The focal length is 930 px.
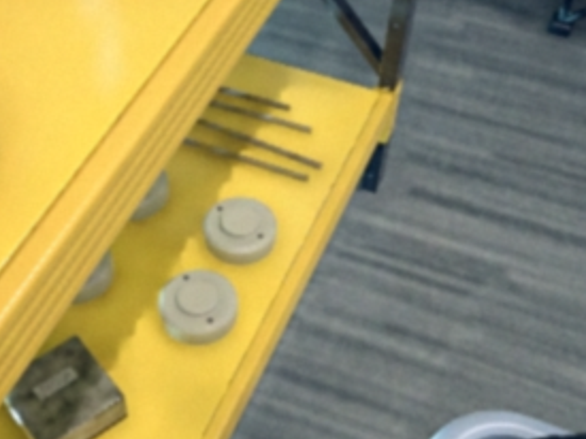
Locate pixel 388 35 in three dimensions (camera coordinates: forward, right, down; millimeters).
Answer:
(1270, 130, -251)

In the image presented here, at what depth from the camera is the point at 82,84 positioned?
1.780ft

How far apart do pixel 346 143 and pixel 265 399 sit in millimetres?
367

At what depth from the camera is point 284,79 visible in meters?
1.36

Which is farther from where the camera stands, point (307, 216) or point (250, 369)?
point (307, 216)

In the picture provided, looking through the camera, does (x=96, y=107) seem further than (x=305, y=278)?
No

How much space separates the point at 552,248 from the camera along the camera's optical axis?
1456 mm

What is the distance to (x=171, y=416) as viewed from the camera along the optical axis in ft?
3.30

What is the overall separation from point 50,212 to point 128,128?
7.1 centimetres

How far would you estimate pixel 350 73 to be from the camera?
1.69 metres

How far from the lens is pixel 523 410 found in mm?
1275

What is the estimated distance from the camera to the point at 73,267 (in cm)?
49.3

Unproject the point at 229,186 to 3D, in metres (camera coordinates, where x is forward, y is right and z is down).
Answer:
(1.223, -0.084, -0.044)

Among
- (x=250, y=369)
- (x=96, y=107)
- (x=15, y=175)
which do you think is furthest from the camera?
(x=250, y=369)

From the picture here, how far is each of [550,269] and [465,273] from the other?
0.13 m

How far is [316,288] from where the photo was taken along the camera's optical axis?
4.553 ft

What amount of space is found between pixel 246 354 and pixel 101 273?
19.8 cm

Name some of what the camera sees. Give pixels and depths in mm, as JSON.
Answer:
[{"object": "dark grey box", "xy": [67, 401], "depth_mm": 960}, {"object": "round grey disc", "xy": [252, 233], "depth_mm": 1132}]
